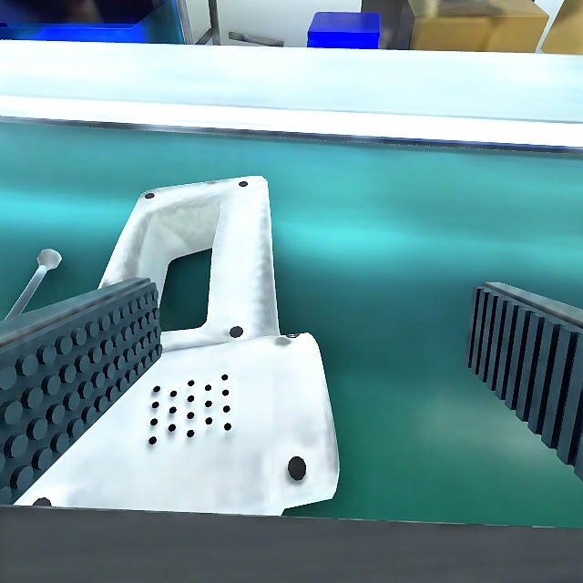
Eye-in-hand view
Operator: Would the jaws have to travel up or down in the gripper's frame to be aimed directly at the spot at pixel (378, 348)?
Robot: Down.
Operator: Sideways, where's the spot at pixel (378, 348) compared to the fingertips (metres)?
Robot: Right: 0.038 m.
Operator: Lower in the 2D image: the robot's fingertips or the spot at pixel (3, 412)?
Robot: The spot at pixel (3, 412).
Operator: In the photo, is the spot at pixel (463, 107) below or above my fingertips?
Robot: Above.
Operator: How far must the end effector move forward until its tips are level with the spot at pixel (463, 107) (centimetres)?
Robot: 31.7 cm.
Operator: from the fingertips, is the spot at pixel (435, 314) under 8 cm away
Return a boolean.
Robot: False
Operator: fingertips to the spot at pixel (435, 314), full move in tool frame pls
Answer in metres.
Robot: Right: 0.075 m, down: 0.030 m, forward: 0.102 m.
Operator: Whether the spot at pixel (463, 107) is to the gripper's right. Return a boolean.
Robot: True
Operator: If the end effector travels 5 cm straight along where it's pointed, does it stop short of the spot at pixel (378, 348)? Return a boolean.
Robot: True
